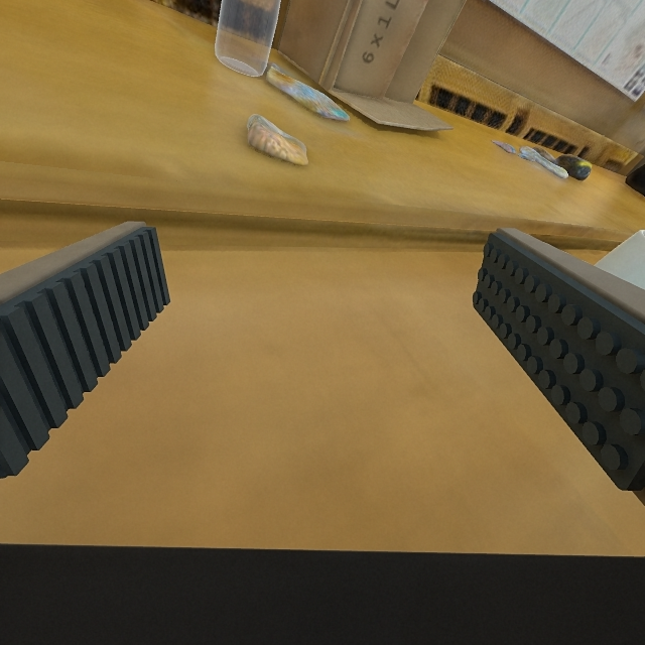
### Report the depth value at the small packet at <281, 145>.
The small packet at <281, 145> sits about 30.8 cm away.

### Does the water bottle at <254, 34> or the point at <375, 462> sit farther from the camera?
The water bottle at <254, 34> is the farther one.

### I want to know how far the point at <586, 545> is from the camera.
Close to 23.1 cm.

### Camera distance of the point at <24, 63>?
Its depth is about 26.0 cm.

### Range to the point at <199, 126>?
About 29.9 cm.

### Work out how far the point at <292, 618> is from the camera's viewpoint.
Maybe 1.7 cm.

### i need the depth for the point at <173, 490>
It's about 16.5 cm away.

